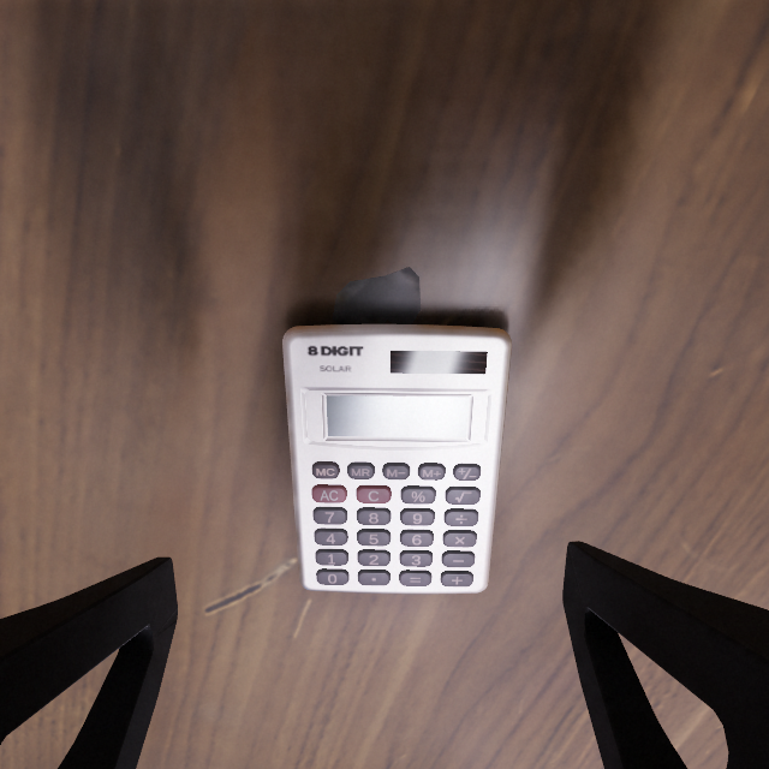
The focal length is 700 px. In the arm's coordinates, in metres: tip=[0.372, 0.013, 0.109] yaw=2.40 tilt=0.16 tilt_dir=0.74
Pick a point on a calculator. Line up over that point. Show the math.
Calculator: at (413, 490)
Going straight down, the gripper lands at: (376, 441)
Gap right in the picture ~ 0.010 m
Gap up in the picture ~ -0.015 m
Picture right, in the arm's axes = (cos(yaw), sin(yaw)) = (cos(2.40), sin(2.40)) = (-0.737, 0.675)
Picture up, in the arm's axes = (-sin(yaw), cos(yaw)) = (-0.675, -0.737)
Move = gap right * picture right + gap up * picture up = 0.010 * (-0.737, 0.675) + (-0.015) * (-0.675, -0.737) = (0.003, 0.018) m
Goal = tip + move = (0.372, 0.013) + (0.003, 0.018) = (0.375, 0.031) m
Distance to move = sqrt(0.003**2 + 0.018**2) = 0.018 m
Lined up to begin with (within 0.02 m)? 0.018 < 0.02, so yes
